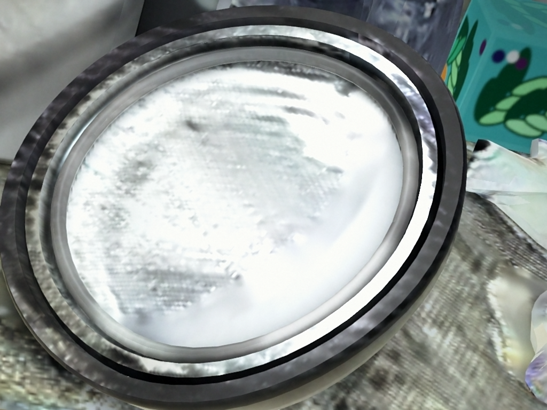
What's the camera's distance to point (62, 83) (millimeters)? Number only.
819
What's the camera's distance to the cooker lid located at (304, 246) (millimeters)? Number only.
698
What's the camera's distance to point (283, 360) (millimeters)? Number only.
642
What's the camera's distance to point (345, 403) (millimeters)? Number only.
745
